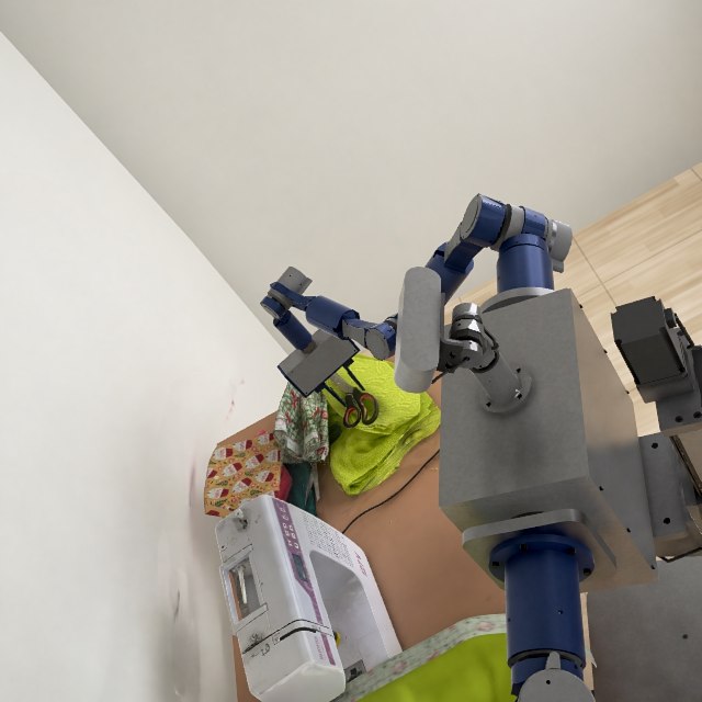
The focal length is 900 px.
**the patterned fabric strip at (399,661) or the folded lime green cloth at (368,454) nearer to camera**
The patterned fabric strip.

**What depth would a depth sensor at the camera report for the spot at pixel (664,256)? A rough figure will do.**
Approximately 9ft.

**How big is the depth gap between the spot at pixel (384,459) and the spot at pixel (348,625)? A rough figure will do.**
Approximately 1ft.

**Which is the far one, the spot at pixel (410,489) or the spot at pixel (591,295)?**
The spot at pixel (591,295).

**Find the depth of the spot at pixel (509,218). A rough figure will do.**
Approximately 4ft.

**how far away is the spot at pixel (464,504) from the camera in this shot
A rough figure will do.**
Approximately 3ft.

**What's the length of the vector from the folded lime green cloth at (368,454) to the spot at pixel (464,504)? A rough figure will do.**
Approximately 3ft.

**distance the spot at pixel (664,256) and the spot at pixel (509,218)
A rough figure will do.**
Approximately 6ft.

